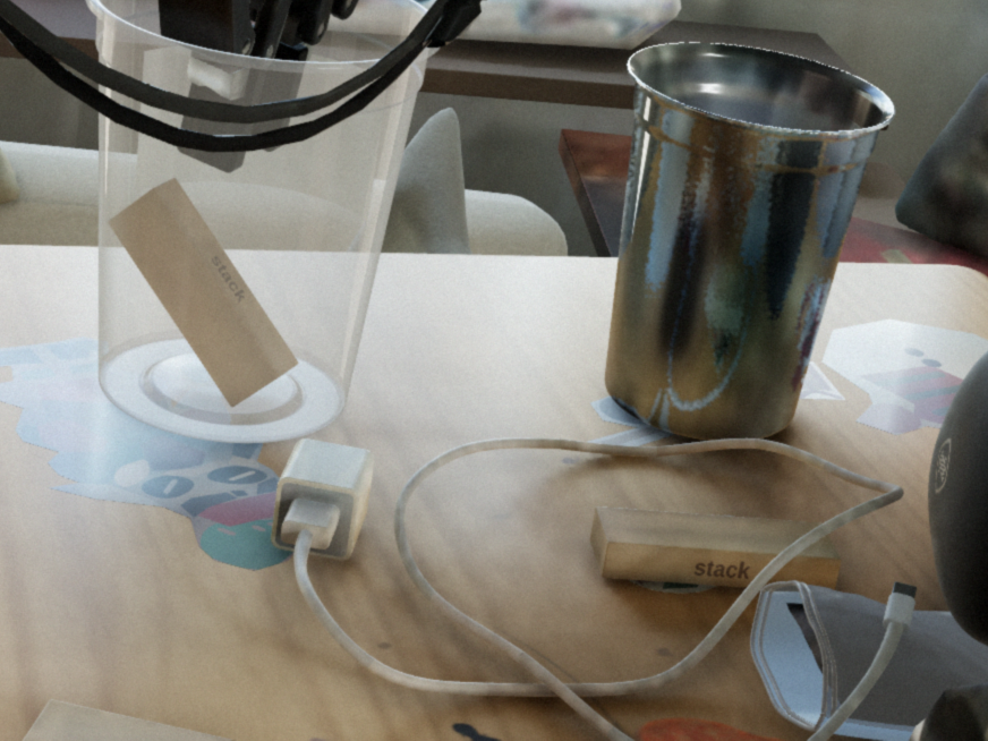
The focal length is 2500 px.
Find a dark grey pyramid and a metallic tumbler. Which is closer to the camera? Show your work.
Dark grey pyramid: pixel (971, 199), depth ≈ 225.0 cm
Metallic tumbler: pixel (737, 156), depth ≈ 83.0 cm
Compare the depths: 83.0 < 225.0
Answer: metallic tumbler
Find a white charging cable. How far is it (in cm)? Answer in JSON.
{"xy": [309, 531], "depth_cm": 73.8}
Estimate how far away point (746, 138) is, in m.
0.827
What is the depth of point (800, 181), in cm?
83.6
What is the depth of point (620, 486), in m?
0.838
